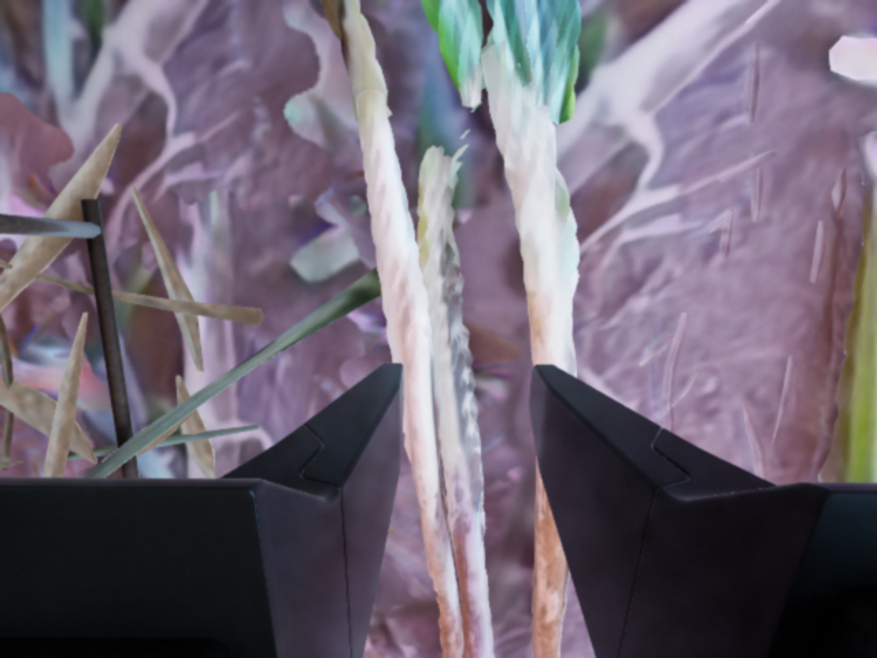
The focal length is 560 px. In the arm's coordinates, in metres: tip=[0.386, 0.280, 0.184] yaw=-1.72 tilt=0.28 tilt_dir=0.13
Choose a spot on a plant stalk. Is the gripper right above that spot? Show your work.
Plant stalk: pixel (426, 476)
Spot straight below the gripper: (470, 309)
Offset right in the picture ≈ -0.019 m
Offset up in the picture ≈ -0.076 m
Picture right, in the arm's axes = (cos(yaw), sin(yaw)) = (cos(-1.72), sin(-1.72)) = (-0.149, -0.989)
Picture up, in the arm's axes = (-sin(yaw), cos(yaw)) = (0.989, -0.149)
Move = offset right * picture right + offset up * picture up = -0.019 * (-0.149, -0.989) + (-0.076) * (0.989, -0.149) = (-0.072, 0.030) m
New position = tip + move = (0.386, 0.280) + (-0.072, 0.030) = (0.314, 0.310) m
Distance to move = sqrt((-0.072)^2 + 0.030^2) = 0.078 m
Lined up (within 0.02 m)? 0.078 >= 0.02, so no
